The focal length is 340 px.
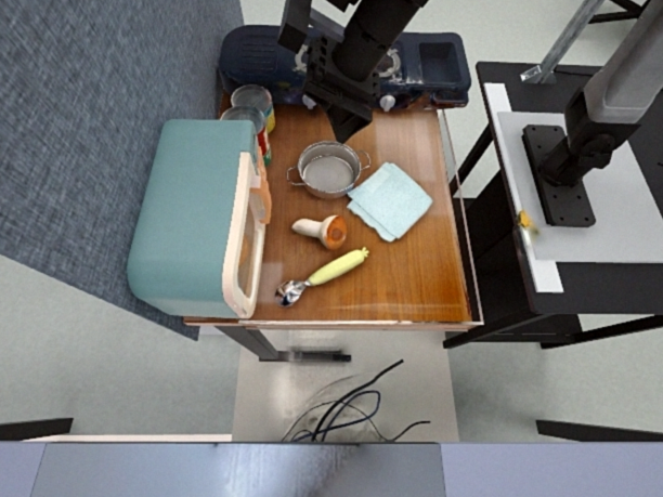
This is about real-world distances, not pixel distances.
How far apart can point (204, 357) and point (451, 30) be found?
1.957 metres

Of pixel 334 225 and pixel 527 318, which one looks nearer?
pixel 334 225

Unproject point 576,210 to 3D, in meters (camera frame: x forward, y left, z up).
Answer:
(0.536, -0.388, 0.060)

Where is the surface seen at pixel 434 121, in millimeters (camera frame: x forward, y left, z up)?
(625, -192, 236)

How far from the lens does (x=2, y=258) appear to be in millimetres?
1180

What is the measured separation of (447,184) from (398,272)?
0.610 ft

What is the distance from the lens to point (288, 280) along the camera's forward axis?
47.7 cm

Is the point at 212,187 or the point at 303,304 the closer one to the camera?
the point at 212,187

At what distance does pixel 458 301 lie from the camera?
19.37 inches

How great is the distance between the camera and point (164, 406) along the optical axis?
1025 mm

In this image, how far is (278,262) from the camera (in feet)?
1.647

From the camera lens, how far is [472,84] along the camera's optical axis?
1.629 metres

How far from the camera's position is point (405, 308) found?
1.589 ft

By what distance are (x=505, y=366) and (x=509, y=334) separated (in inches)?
7.69

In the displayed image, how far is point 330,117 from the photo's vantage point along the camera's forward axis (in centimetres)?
46.6

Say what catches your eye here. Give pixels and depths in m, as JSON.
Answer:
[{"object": "light blue cloth", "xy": [398, 199], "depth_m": 0.542}, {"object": "silver metal pot", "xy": [339, 165], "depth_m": 0.575}]

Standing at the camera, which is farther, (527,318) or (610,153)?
(527,318)

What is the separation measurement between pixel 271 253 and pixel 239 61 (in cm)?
36.8
